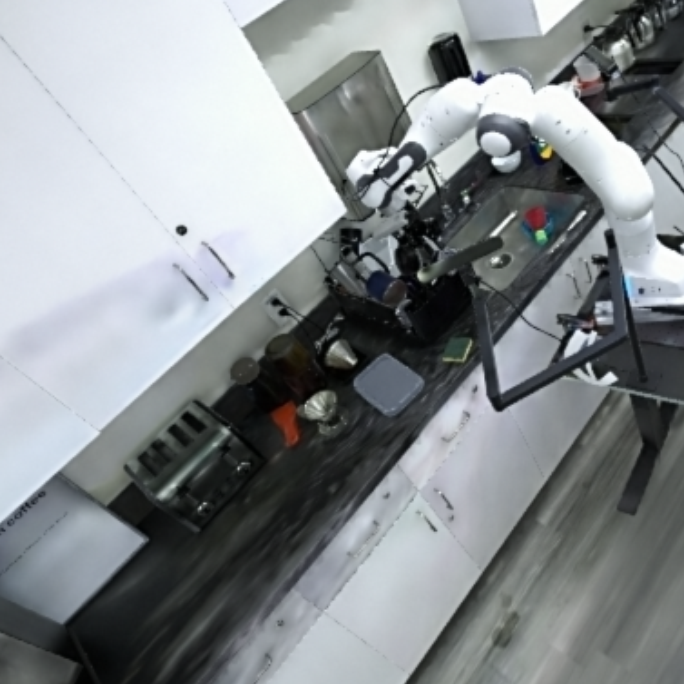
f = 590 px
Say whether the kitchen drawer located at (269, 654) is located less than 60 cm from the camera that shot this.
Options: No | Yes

No

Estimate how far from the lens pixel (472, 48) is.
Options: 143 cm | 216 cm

216 cm

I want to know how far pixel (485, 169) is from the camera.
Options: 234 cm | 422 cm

234 cm

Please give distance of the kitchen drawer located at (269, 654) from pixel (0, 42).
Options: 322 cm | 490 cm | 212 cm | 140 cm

140 cm

